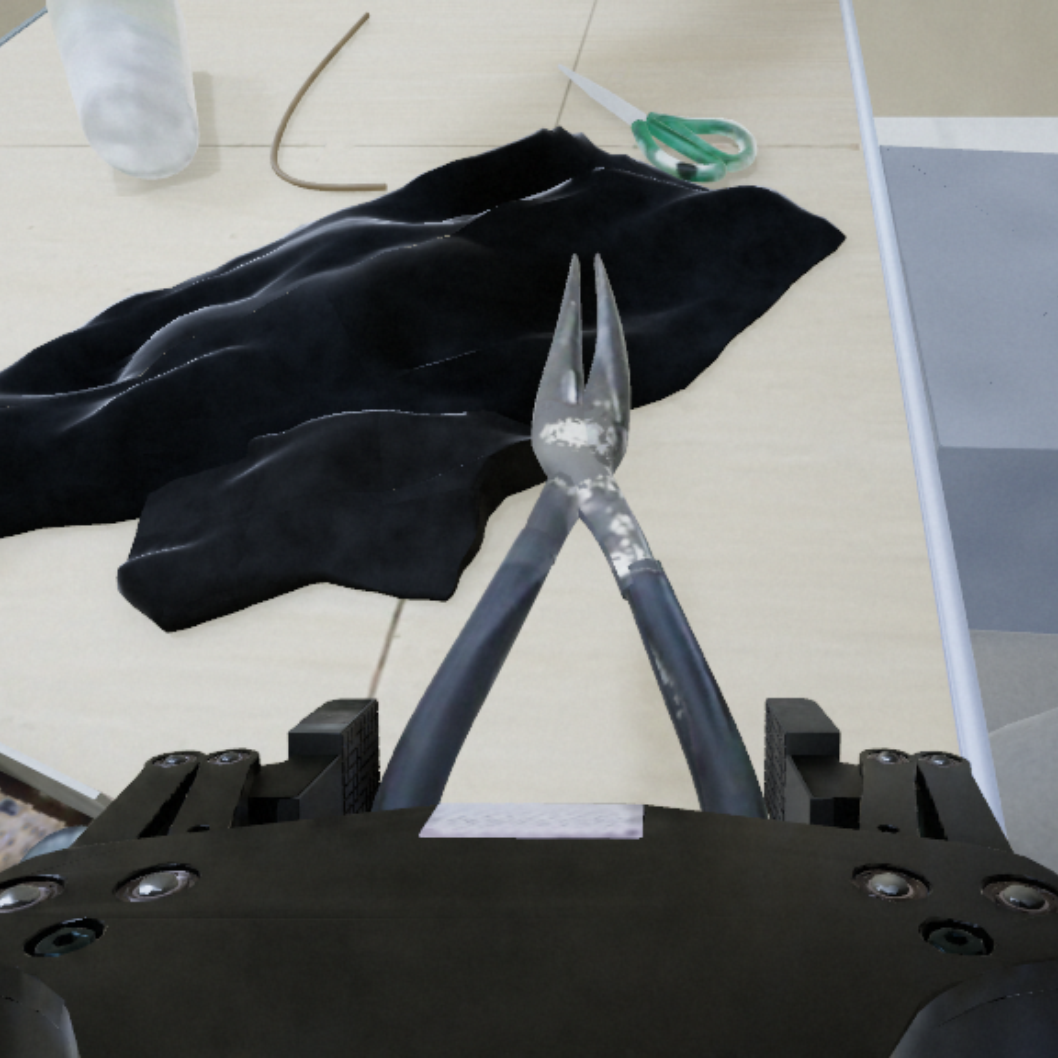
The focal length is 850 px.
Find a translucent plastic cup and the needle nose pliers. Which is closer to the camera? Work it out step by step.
Translucent plastic cup: at (116, 92), depth ~ 42.1 cm
Needle nose pliers: at (570, 414), depth ~ 17.7 cm
Depths: 17.7 < 42.1
Closer to the camera: needle nose pliers
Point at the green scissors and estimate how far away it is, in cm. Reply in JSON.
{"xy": [678, 129], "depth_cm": 45.4}
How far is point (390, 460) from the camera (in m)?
0.291
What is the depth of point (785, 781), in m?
0.120
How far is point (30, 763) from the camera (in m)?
0.193
